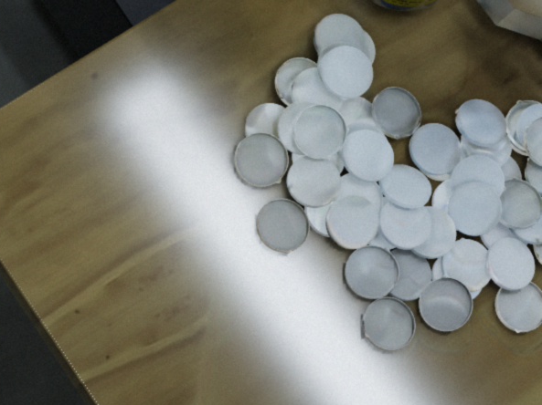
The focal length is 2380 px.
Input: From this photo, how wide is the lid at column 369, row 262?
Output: About 0.06 metres
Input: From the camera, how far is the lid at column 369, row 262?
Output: About 2.40 metres
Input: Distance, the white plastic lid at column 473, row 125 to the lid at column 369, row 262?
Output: About 0.19 metres
